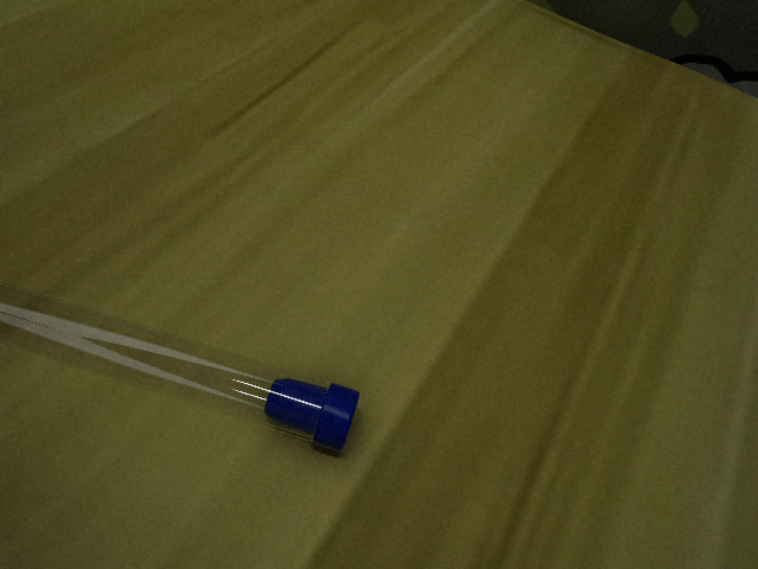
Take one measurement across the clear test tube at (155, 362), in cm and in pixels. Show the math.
True size ≈ 1.5 cm
Opposite edges: (146, 390), (165, 332)
Size in the image = √((165 − 146)² + (390 − 332)²) = 61 px
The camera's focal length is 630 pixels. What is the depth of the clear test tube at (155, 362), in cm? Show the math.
Distance = focal length × true size ÷ size in the image = 630 × 1.5 ÷ 61 = 15.5 cm
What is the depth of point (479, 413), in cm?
18.0
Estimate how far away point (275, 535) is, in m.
0.148
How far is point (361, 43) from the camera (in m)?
0.298
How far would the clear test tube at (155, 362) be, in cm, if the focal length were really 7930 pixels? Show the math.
Distance = focal length × true size ÷ size in the image = 7930 × 1.5 ÷ 61 = 195.0 cm
